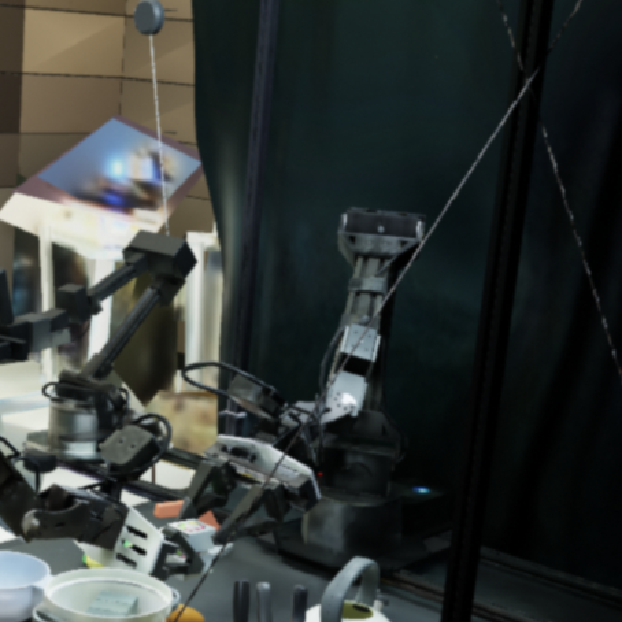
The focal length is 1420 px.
Q1. Depth to the surface at (458, 244), please. Reply in plain English.
A1. The depth is 2.03 m.

Q2. How far is it from the surface at (441, 545) over to the surface at (254, 181)? Reply in plain English.
A2. Roughly 0.60 m.

Q3. Taking depth into account, what's the distance between the surface at (99, 518) and the surface at (328, 499)? Reply in plain English.
A3. The distance is about 0.51 m.

Q4. Work out how far the surface at (485, 476) is from the camera's viewpoint. Reply in plain English.
A4. About 1.23 m.

Q5. In terms of distance to the camera, which is greater: the surface at (254, 181) or the surface at (99, 518)? Reply in plain English.
A5. The surface at (254, 181) lies farther out.

Q6. is the surface at (114, 482) closer than 2 m to the camera
Write 1 for yes and 0 for no.
A6. 1

Q7. distance camera the surface at (441, 545)
Reply in plain English.
A7. 1.93 m from the camera.

